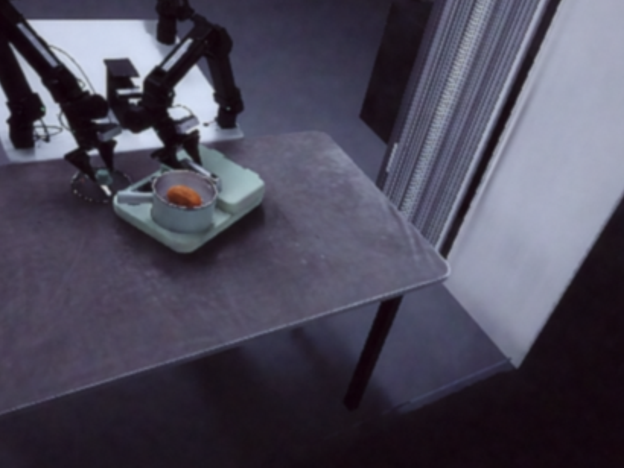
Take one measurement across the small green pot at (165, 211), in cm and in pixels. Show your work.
True size: about 23.7 cm
Edges: (117, 202), (215, 202)
Apparent size = 215 - 117 = 98 px
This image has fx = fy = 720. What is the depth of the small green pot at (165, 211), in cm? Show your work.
Depth = focal length * true size / apparent size = 720 * 23.7 / 98 = 174.1 cm
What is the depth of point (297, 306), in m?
1.854
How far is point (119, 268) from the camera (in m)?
1.768
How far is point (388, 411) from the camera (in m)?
2.555
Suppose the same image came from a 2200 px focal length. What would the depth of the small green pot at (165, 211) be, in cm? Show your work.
Depth = focal length * true size / apparent size = 2200 * 23.7 / 98 = 532.0 cm
